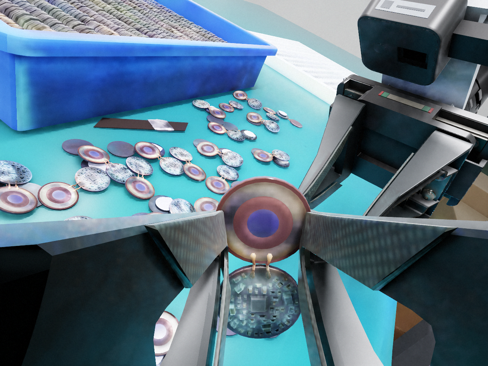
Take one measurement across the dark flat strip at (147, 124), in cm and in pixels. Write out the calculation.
True size ≈ 9.6 cm
Edge pixels: (98, 122), (186, 126)
Apparent size = √((186 - 98)² + (126 - 122)²) = 88 px
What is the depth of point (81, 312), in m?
0.02
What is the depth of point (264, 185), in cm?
7.4
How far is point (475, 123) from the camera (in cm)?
17.7
